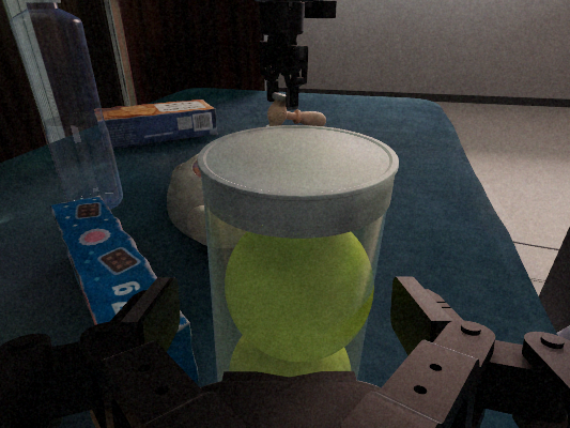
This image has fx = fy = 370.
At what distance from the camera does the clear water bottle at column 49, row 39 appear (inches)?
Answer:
13.3
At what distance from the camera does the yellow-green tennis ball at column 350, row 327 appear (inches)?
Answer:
5.8
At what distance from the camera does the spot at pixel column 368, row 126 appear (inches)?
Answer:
29.7
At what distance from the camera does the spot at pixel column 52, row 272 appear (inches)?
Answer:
13.3
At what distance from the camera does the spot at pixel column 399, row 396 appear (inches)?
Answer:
2.7
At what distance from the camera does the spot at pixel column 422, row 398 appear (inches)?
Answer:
2.7
